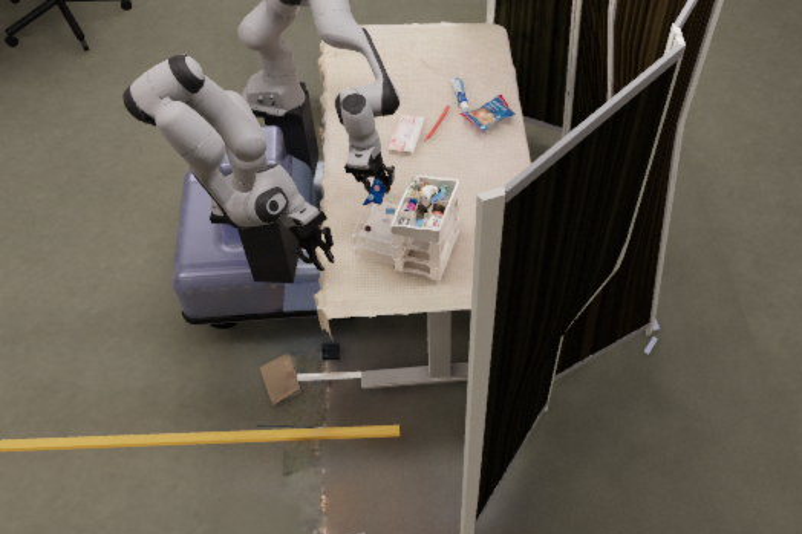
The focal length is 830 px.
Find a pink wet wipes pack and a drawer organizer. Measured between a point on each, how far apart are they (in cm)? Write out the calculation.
Pink wet wipes pack: at (407, 129), depth: about 292.2 cm
Drawer organizer: at (386, 236), depth: about 258.2 cm
Gap in the image plane: about 40.7 cm
Depth gap = 292.2 - 258.2 = 34.0 cm
Distance = sqrt(gap in the image plane^2 + depth gap^2) = sqrt(40.7^2 + 34.0^2) = 53.0 cm
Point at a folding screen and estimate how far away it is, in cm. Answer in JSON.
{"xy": [554, 230], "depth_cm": 173.5}
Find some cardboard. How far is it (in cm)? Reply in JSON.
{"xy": [276, 383], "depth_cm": 314.2}
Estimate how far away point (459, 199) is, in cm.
278.1
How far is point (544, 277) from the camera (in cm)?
186.1
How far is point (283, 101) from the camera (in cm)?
291.6
